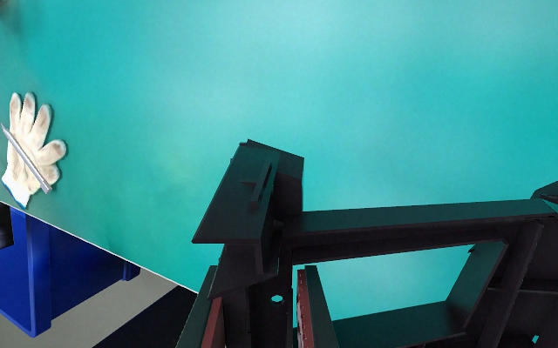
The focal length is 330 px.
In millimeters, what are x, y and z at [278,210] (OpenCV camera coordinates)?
(0, 14, 123)

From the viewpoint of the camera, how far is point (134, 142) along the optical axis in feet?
1.499

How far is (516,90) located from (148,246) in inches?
18.81

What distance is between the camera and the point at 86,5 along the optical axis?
0.441 m

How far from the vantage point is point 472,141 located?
28.3 centimetres

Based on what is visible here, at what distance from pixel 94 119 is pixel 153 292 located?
1.507 meters

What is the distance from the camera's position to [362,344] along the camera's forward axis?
0.447ft

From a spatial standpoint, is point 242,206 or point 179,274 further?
point 179,274

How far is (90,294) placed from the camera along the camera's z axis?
3.667ft

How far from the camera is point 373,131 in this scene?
0.316 m

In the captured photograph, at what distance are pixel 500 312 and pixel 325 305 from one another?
8.0 cm

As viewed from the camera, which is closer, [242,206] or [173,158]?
[242,206]

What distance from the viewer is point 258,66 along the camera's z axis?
35.3cm

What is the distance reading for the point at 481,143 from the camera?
0.280 metres

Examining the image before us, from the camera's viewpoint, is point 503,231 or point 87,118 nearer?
point 503,231

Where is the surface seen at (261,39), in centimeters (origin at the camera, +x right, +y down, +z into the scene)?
(-1.8, -14.0, 34.5)

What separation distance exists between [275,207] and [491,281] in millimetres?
97
